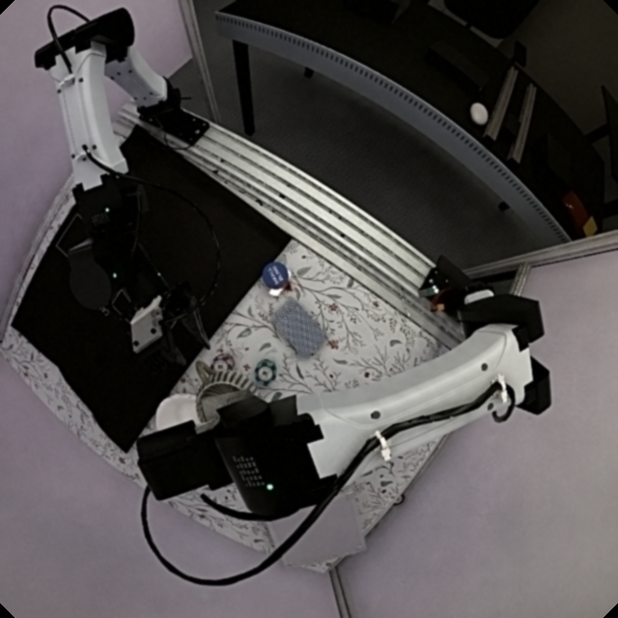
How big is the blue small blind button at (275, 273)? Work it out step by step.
Physical size ~ 4.9 cm
Opposite edges: (275, 261), (275, 287)
Size in the image = 287 - 261 = 26 px
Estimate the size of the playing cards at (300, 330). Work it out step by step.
Physical size ~ 8.9 cm
Opposite edges: (286, 315), (316, 348)
Size in the image = sqrt((316 - 286)**2 + (348 - 315)**2) = 45 px
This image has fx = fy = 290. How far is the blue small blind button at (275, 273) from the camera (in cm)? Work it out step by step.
Depth = focal length * physical size / size in the image = 290 * 4.9 / 26 = 54.7 cm
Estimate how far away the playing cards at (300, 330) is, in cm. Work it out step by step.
Depth = focal length * physical size / size in the image = 290 * 8.9 / 45 = 57.4 cm
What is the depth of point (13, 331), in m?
0.50
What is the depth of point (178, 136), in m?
0.55
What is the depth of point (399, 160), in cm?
143.9
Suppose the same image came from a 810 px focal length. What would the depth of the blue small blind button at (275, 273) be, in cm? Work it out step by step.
Depth = focal length * physical size / size in the image = 810 * 4.9 / 26 = 152.7 cm
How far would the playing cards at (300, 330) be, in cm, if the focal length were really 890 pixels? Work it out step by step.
Depth = focal length * physical size / size in the image = 890 * 8.9 / 45 = 176.0 cm
